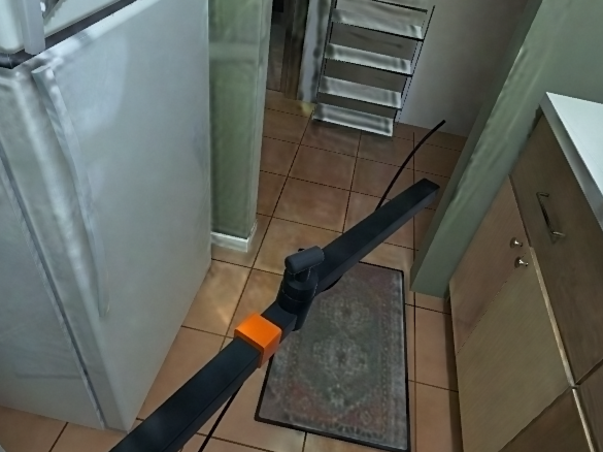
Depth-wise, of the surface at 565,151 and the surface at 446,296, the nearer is the surface at 565,151.
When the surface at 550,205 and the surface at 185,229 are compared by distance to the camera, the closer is the surface at 550,205.
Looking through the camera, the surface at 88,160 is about seventy-four centimetres away.
